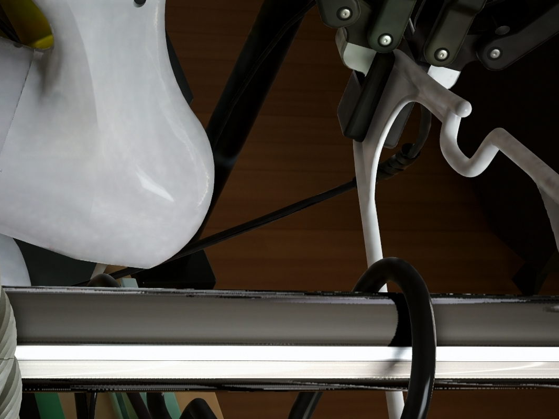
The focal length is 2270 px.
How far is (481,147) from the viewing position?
723 mm

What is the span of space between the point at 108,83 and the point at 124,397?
50.7 cm

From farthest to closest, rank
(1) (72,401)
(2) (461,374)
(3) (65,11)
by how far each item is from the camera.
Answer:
(1) (72,401), (3) (65,11), (2) (461,374)

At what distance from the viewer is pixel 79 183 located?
1.290 meters

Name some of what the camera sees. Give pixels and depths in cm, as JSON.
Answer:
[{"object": "black coat hanger", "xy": [420, 317], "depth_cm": 52.6}]

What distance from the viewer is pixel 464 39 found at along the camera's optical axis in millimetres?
824

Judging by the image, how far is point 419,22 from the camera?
835mm

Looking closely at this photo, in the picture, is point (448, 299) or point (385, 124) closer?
point (448, 299)

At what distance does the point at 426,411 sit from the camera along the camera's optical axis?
20.58 inches

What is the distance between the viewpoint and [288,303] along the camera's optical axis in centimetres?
52.1

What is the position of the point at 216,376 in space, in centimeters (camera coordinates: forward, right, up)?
(51.1, -1.4, -3.8)

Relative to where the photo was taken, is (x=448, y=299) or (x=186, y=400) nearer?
(x=448, y=299)

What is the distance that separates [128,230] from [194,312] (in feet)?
2.628

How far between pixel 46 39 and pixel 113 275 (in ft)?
0.996

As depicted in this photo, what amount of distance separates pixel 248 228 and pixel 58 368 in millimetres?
972

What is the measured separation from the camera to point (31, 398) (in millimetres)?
1657

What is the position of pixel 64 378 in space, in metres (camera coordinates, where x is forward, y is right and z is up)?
(0.496, -0.047, -0.037)

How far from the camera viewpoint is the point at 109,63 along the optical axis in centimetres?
126.9
